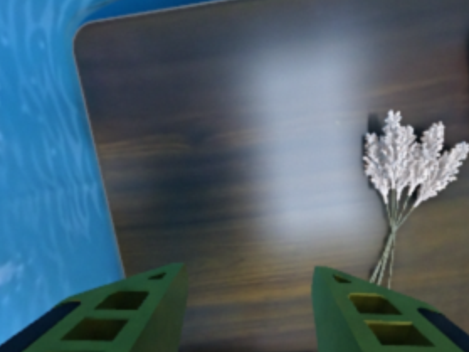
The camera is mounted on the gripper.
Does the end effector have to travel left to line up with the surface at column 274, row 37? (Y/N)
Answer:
N
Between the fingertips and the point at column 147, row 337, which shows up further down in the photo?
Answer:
The point at column 147, row 337 is further down in the photo.
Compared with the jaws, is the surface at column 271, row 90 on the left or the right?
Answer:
Right, as far as I can tell.
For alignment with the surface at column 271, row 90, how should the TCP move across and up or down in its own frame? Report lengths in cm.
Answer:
Go 2 centimetres to the right and 4 centimetres up.
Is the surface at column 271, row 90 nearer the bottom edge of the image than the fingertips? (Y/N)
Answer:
N.
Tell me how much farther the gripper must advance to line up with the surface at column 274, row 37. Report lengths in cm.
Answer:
The surface at column 274, row 37: 27 centimetres.
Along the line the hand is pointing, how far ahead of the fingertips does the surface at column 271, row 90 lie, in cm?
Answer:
Roughly 25 centimetres ahead of the tips.
